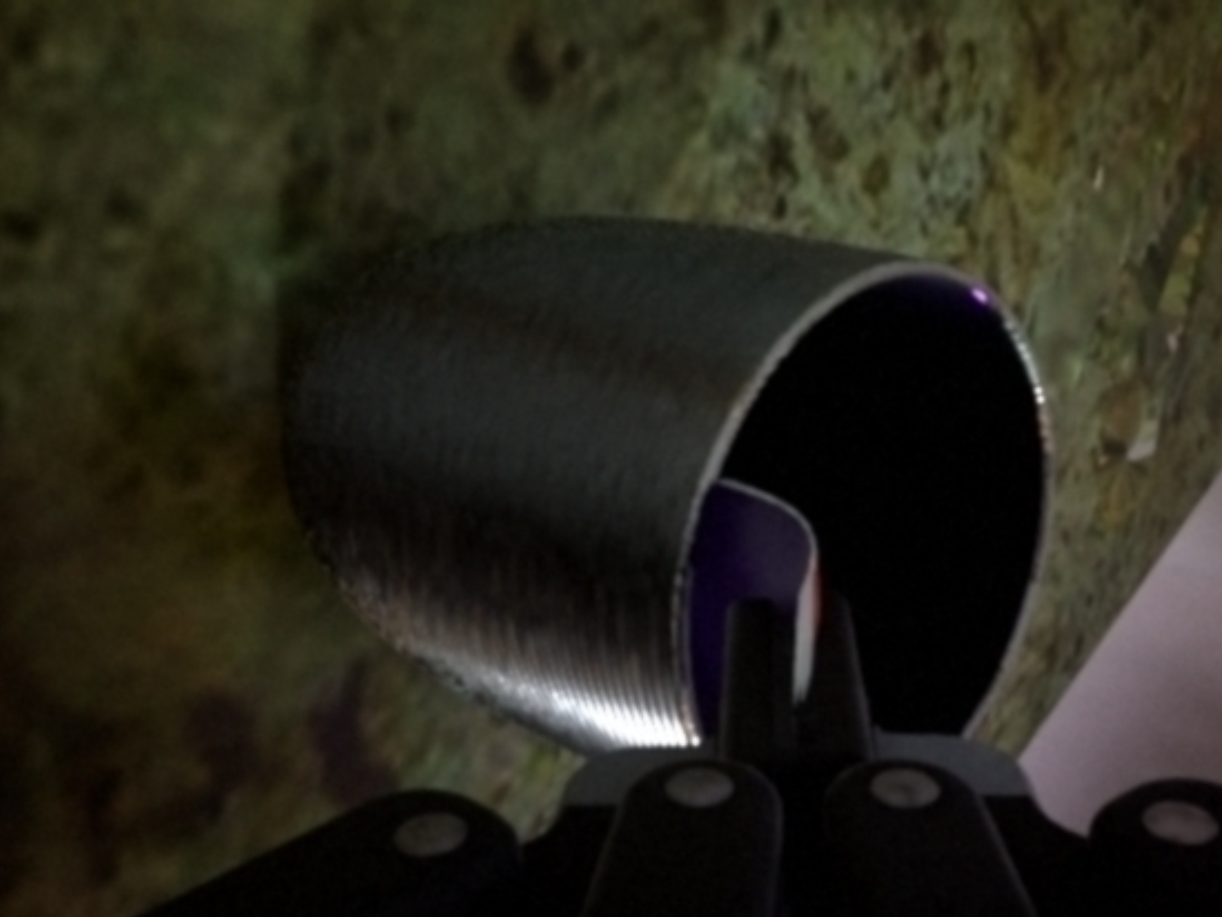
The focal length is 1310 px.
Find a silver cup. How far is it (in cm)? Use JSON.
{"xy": [521, 461], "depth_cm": 16.3}
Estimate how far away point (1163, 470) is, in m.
0.474
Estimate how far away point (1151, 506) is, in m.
0.473
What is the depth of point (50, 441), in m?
0.198
